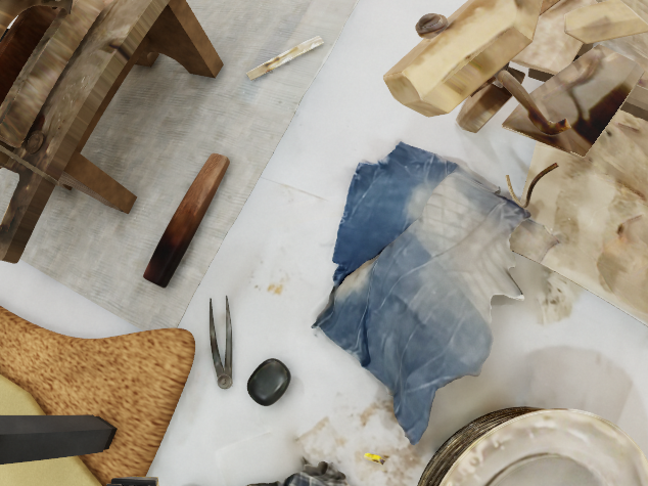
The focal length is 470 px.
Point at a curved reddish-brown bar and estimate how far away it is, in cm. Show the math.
Location: (184, 227)
Edges: (153, 283), (221, 154)
Apparent size = √((221 - 153)² + (283 - 154)²) = 146 px
Real size ≈ 23.6 cm
Distance = focal length × real size / apparent size = 470 × 23.6 / 146 = 76.0 cm
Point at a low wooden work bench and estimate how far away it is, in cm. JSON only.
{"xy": [53, 58], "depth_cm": 53.0}
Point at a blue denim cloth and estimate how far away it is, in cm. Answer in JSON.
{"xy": [396, 228], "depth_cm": 66.2}
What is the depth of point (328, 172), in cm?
70.8
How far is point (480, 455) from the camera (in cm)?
44.3
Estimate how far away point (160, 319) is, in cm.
73.6
